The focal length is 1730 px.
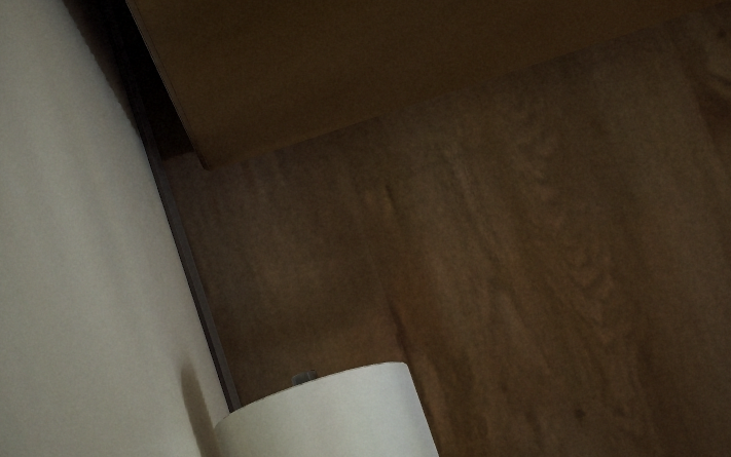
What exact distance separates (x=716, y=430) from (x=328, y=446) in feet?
2.08

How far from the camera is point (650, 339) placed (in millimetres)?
1494

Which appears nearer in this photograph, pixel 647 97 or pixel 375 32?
pixel 375 32

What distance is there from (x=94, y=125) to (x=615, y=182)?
2.126 ft

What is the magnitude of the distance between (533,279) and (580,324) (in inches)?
2.20

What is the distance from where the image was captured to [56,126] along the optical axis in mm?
791

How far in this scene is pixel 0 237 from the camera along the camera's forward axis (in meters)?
0.53

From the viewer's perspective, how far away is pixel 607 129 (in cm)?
153.8

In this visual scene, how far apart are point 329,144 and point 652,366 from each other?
34.3 cm

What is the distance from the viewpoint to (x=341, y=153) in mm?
1539

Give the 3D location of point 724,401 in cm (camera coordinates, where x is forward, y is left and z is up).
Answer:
(148.0, -30.7, -14.8)

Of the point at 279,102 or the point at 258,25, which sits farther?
the point at 279,102

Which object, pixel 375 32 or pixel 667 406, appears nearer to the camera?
pixel 375 32

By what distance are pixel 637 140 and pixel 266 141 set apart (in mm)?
344

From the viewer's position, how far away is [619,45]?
1555 millimetres

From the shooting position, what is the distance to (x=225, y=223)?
5.010ft

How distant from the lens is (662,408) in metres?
1.48

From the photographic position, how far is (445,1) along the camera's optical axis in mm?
1229

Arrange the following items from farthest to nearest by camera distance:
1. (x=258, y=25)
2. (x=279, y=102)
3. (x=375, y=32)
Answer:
(x=279, y=102) > (x=375, y=32) > (x=258, y=25)

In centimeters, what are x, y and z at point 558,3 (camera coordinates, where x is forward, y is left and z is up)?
(132.0, -14.7, 17.1)

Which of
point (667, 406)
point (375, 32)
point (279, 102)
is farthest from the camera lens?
point (667, 406)

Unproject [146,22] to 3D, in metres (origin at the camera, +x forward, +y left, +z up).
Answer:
(1.085, 0.137, 0.129)

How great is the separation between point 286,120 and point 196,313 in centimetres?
16.9
